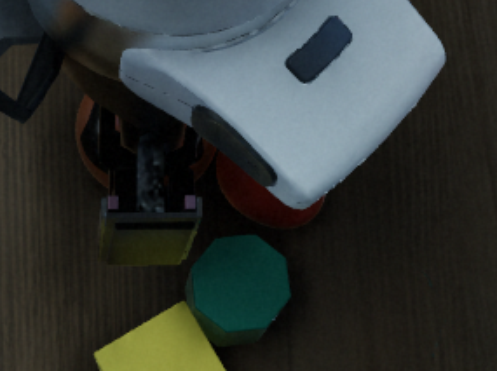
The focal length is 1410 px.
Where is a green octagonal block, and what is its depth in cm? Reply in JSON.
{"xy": [229, 276], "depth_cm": 54.6}
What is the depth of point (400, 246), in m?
0.60
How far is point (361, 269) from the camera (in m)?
0.60
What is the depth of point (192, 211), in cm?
46.9
